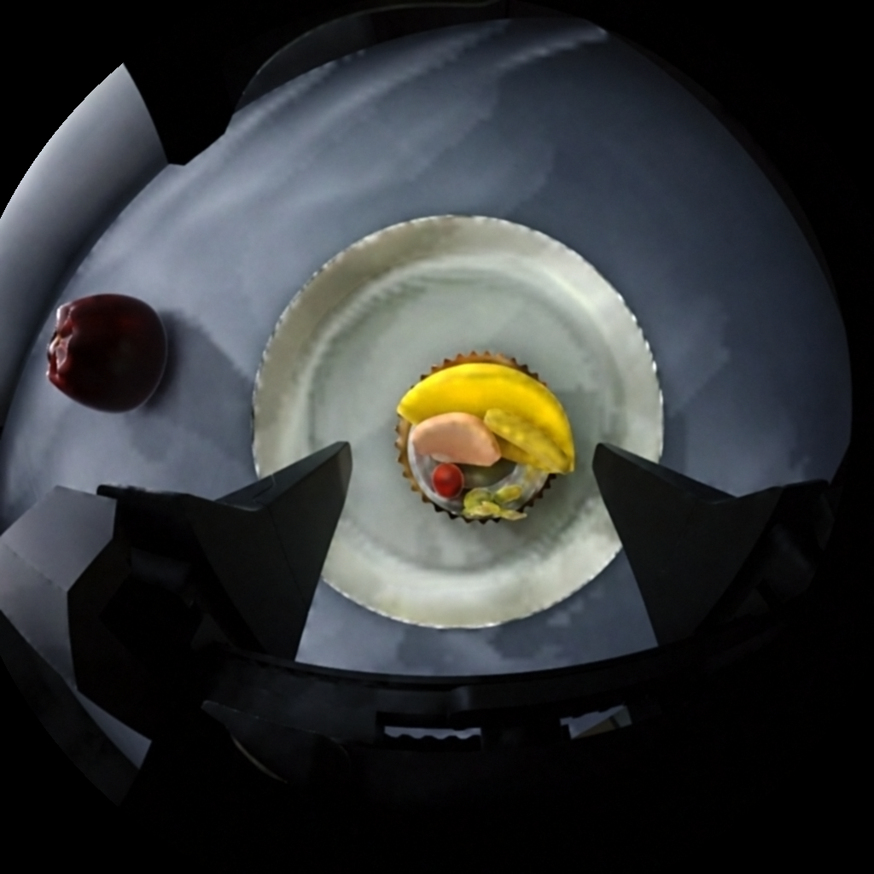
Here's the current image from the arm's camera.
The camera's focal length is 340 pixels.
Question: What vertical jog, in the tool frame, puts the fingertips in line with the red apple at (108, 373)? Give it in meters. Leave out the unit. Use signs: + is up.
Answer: 0.036

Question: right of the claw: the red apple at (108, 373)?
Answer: no

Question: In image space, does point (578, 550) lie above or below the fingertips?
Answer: below

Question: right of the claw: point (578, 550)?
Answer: yes

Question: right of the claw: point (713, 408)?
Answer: yes

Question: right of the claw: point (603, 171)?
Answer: yes

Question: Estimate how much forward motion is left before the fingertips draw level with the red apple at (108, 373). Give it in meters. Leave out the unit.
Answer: 0.016

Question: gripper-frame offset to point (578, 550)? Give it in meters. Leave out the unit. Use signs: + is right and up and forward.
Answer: [0.058, -0.063, 0.015]

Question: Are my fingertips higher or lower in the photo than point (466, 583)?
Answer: higher

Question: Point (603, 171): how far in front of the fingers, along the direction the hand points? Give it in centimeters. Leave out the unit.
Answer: 12.5

